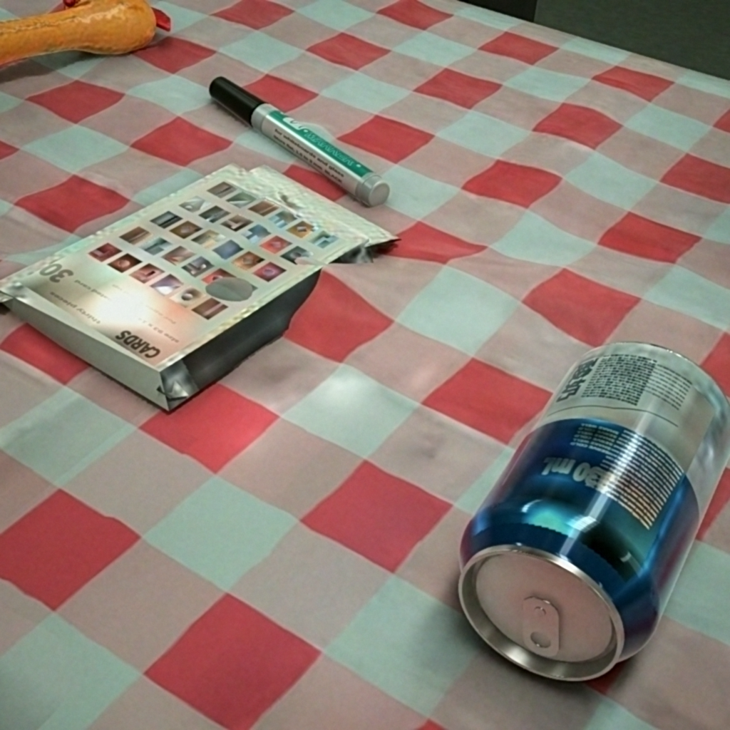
the white card box at x=168, y=335 depth value (m):
0.45
distance camera to the green marker at x=265, y=118 (m):
0.60
sensor-to-black cap at x=243, y=100 distance (m):
0.61
